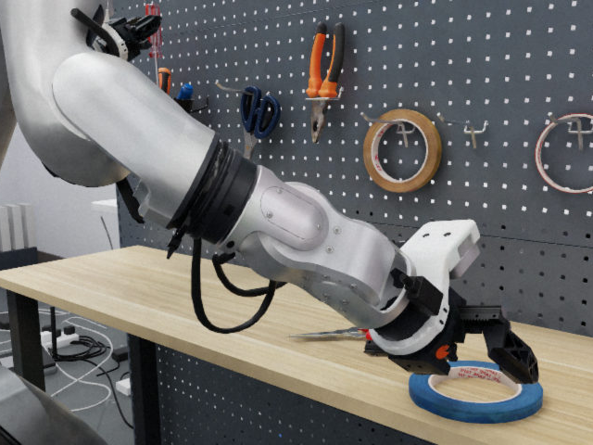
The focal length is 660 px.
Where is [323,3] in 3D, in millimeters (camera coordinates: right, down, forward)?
(39, -311, 942)

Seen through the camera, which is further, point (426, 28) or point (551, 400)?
point (426, 28)

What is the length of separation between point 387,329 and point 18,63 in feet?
0.94

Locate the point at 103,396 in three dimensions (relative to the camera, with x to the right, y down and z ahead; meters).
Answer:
(-0.621, 0.559, 2.143)

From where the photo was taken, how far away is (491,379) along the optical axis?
2.062 feet

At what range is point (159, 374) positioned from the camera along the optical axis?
4.513ft

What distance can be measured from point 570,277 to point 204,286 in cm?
52.3

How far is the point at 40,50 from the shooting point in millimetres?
386

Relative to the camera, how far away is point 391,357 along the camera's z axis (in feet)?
1.59

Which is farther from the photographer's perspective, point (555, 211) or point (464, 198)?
point (464, 198)

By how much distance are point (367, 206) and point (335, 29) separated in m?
0.25

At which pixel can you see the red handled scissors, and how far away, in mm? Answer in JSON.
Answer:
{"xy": [338, 333], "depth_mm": 755}

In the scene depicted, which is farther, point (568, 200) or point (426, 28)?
point (426, 28)

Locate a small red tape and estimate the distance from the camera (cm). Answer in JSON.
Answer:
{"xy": [548, 127], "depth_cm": 71.7}

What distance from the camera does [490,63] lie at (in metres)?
0.78

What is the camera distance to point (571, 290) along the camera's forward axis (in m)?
0.75

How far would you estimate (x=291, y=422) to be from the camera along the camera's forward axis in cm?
111.1

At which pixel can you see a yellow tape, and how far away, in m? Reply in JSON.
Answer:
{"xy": [422, 126], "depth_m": 0.838}

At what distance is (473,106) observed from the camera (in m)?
0.80

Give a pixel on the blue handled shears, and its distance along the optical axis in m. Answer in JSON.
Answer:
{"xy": [253, 138], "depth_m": 1.036}

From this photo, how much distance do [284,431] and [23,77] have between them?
2.870ft
